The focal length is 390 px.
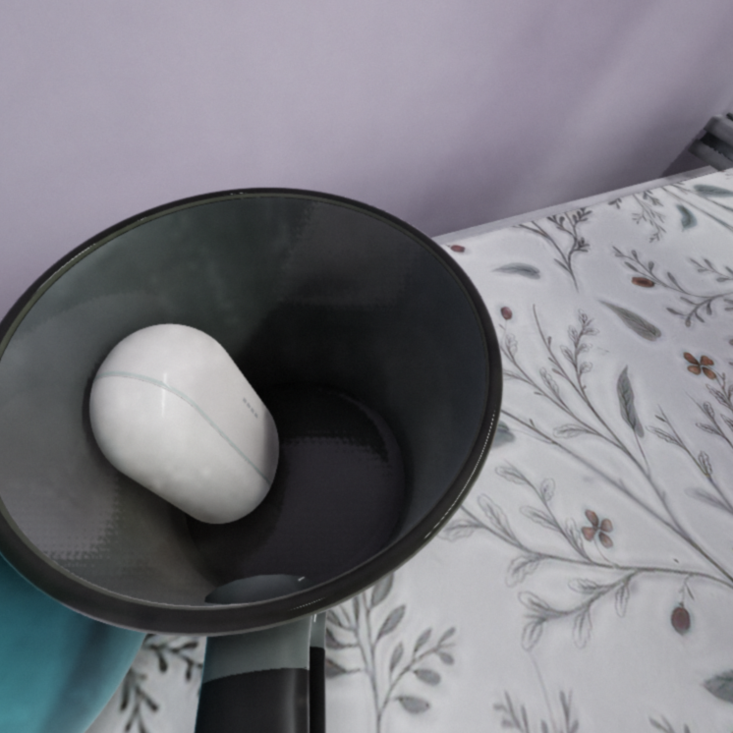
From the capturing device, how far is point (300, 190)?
9.6cm

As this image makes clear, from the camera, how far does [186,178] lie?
0.201 m

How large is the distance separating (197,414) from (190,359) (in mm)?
13

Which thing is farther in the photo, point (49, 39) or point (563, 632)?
point (49, 39)

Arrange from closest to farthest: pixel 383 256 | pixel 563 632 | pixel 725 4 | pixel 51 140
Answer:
pixel 383 256 → pixel 563 632 → pixel 51 140 → pixel 725 4

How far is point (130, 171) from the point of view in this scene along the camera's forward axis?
0.618 feet

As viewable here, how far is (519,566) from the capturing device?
5.24 inches

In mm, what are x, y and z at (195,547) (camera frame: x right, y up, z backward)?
(-54, -57, -124)

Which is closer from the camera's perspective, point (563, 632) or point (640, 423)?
point (563, 632)

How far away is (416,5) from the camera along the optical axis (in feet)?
0.595

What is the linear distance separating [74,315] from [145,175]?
144mm

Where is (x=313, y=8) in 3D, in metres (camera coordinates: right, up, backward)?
(-0.022, 0.152, -0.167)

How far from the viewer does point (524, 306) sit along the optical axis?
0.199 meters

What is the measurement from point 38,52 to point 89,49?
0.055 feet

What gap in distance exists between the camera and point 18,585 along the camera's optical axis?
0.219ft

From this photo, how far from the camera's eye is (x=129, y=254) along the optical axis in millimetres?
90

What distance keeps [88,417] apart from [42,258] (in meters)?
0.169

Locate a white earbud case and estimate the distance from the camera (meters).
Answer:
(173,436), 0.085 meters
